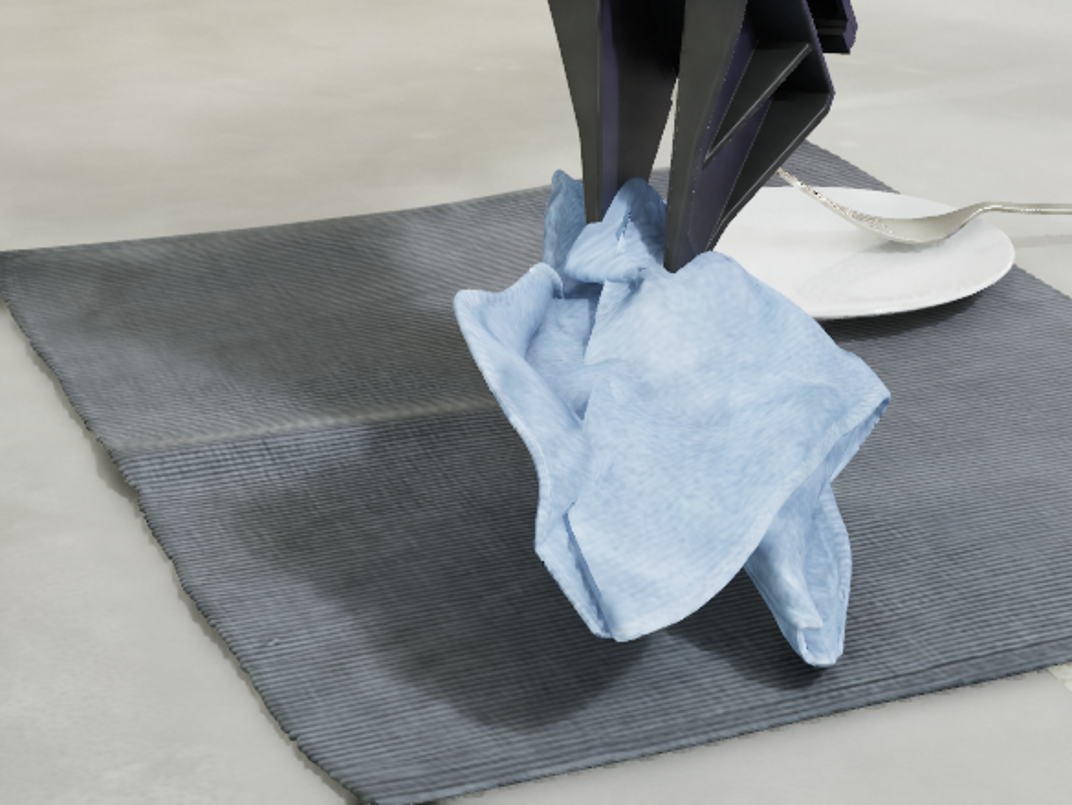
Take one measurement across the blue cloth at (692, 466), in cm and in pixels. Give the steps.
Actual size: about 12.4 cm
Edge pixels: (476, 289), (848, 594)
Size in the image = sqrt((848 - 476)^2 + (594 - 289)^2) = 481 px
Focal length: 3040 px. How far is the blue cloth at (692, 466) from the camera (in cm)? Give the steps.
Depth = focal length * actual size / size in the image = 3040 * 12.4 / 481 = 78.4 cm
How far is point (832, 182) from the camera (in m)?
1.140
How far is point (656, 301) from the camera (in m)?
0.806
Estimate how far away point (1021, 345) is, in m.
0.974
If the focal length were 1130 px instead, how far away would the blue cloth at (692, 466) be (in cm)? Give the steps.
Depth = focal length * actual size / size in the image = 1130 * 12.4 / 481 = 29.1 cm
